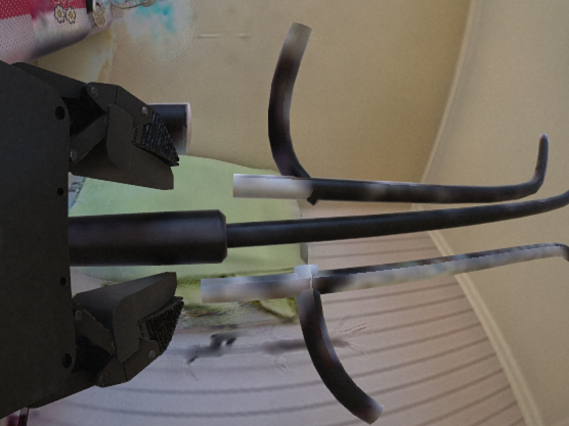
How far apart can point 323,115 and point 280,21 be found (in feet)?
2.224

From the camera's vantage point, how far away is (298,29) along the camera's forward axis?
0.171 m

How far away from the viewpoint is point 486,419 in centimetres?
113.5

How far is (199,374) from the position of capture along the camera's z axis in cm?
132.9

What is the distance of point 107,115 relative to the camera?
0.102 m

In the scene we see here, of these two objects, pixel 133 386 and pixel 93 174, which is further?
pixel 133 386

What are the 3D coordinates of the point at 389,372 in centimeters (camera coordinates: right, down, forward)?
(58.2, 87.0, 141.0)

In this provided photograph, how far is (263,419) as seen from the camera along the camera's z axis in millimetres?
1184

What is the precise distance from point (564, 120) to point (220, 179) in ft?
6.480

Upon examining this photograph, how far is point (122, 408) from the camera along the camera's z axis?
1.106m

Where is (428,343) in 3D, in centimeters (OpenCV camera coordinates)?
(87.9, 78.6, 155.1)

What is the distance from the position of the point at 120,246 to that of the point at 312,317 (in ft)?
0.395

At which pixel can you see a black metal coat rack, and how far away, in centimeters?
(97, 238), 15.3 centimeters

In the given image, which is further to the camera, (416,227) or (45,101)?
(416,227)

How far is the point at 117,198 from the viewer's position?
137.2 cm

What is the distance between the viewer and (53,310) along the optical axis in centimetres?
5.8

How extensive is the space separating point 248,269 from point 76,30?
1368 millimetres

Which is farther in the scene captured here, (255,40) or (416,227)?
(255,40)
